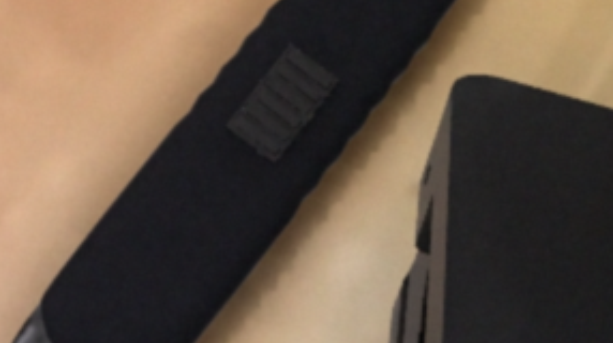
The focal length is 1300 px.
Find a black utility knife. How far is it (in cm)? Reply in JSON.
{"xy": [163, 277], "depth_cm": 19.5}
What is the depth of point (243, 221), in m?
0.20
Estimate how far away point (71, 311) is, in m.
0.19
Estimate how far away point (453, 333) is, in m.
0.10
